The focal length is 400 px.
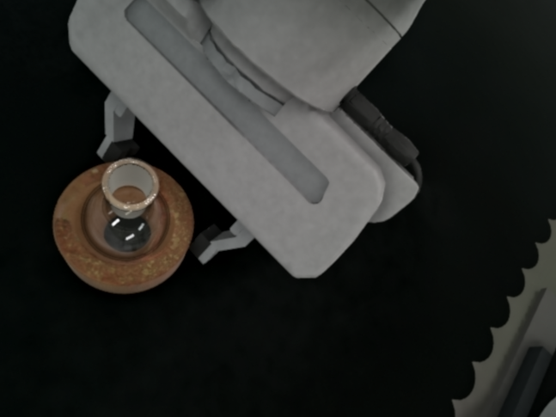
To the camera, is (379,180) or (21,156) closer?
(379,180)

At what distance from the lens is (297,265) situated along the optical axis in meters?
0.214

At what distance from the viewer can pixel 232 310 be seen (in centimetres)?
26.3

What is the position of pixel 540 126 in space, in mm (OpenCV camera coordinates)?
(284, -88, 441)

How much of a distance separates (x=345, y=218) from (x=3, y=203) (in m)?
0.209

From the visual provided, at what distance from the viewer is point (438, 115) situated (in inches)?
15.60

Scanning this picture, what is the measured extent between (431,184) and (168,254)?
244 mm

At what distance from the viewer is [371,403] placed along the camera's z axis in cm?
27.1

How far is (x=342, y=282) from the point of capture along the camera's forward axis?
11.69 inches

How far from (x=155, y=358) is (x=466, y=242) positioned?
0.880ft

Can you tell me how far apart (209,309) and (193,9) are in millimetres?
176

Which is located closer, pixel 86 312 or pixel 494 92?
pixel 86 312

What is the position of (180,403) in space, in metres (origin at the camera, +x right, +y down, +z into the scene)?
(-0.058, 0.116, 0.233)

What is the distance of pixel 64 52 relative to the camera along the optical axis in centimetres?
29.1

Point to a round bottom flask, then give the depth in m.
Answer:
(132, 196), 0.250 m

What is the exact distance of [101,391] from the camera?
8.76 inches

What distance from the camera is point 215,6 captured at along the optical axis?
16.7 cm
